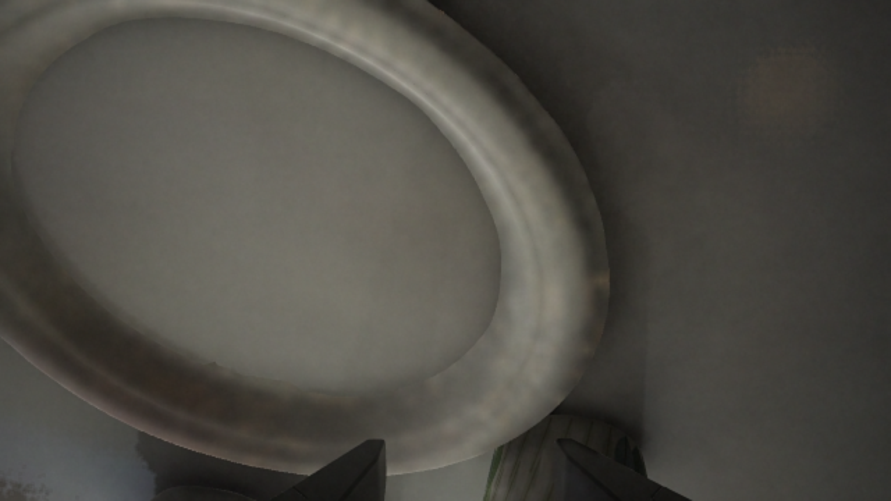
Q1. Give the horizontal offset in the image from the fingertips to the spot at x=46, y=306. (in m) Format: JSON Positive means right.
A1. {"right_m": -0.152}

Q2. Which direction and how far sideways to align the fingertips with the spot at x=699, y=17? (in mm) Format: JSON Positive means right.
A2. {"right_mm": 53}

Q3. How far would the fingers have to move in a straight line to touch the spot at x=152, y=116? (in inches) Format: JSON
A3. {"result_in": 5.1}

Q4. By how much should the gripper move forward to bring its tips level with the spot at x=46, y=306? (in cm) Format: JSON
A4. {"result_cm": 9.7}

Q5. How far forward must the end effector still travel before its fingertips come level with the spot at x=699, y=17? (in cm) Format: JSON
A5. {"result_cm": 3.2}

